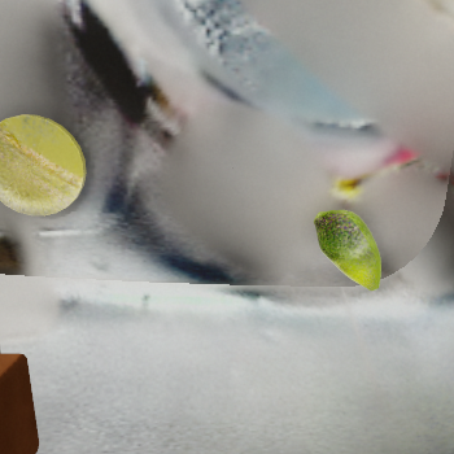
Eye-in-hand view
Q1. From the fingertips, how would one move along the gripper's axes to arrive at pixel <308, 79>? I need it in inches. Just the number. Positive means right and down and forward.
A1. [0.2, -1.3, 7.8]

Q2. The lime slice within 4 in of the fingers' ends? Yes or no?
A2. No.

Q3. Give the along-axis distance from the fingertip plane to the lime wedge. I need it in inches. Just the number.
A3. 7.2

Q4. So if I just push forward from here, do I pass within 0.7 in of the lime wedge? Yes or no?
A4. No.

